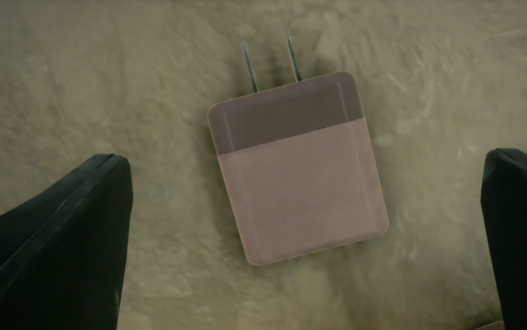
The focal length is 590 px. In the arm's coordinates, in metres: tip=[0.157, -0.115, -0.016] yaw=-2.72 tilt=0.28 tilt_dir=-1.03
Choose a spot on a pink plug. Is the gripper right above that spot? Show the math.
Pink plug: at (291, 152)
Where the gripper would land: (300, 198)
Gap right in the image ≈ -0.003 m
Gap up in the image ≈ 0.012 m
Image right, in the arm's axes = (cos(yaw), sin(yaw)) = (cos(-2.72), sin(-2.72)) = (-0.912, -0.409)
Image up, in the arm's axes = (-sin(yaw), cos(yaw)) = (0.409, -0.912)
Move = gap right × image right + gap up × image up = -0.003 × (-0.912, -0.409) + 0.012 × (0.409, -0.912) = (0.008, -0.010) m
Goal = tip + move = (0.157, -0.115) + (0.008, -0.010) = (0.165, -0.125) m
Distance to move = √(0.008² + (-0.010)²) = 0.013 m
Lined up (within 0.02 m)? 0.013 < 0.02, so yes
